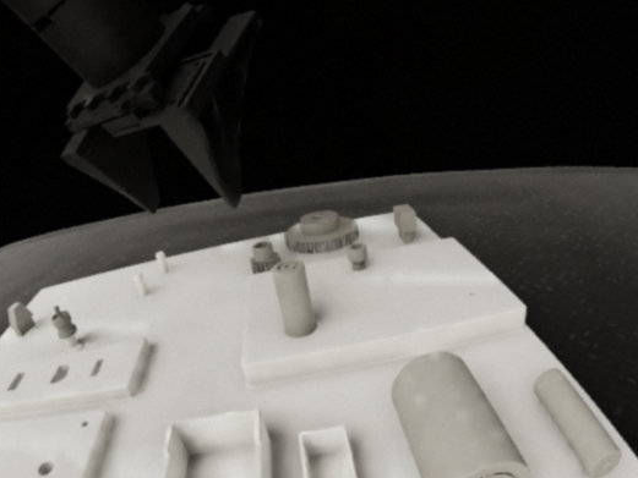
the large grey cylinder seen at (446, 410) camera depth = 129 millimeters
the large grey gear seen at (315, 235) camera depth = 357 millimeters
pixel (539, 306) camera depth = 244 millimeters
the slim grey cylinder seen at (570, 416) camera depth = 137 millimeters
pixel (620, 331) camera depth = 206 millimeters
